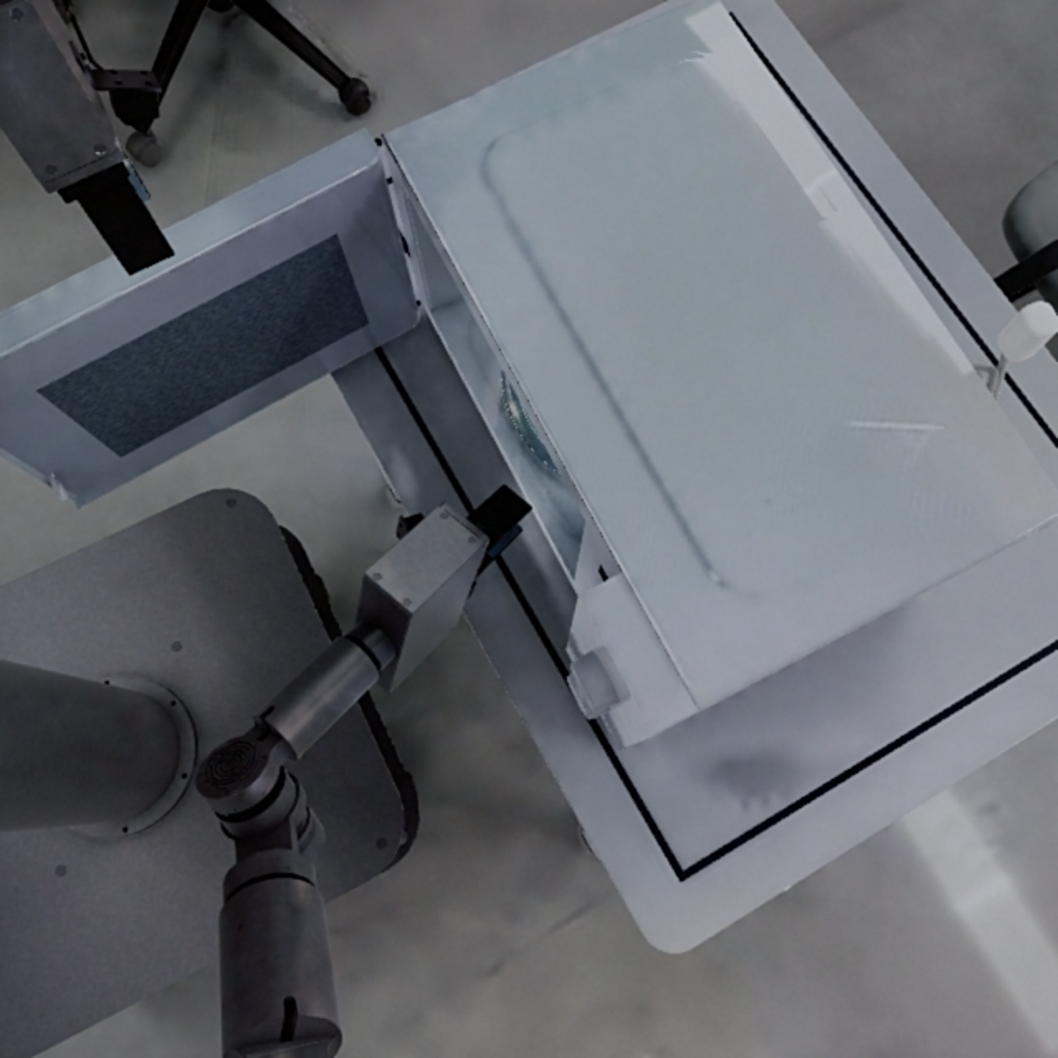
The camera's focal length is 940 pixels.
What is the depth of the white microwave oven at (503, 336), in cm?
63.2
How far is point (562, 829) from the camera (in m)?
1.522
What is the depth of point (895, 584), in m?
0.569
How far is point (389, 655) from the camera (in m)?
0.674
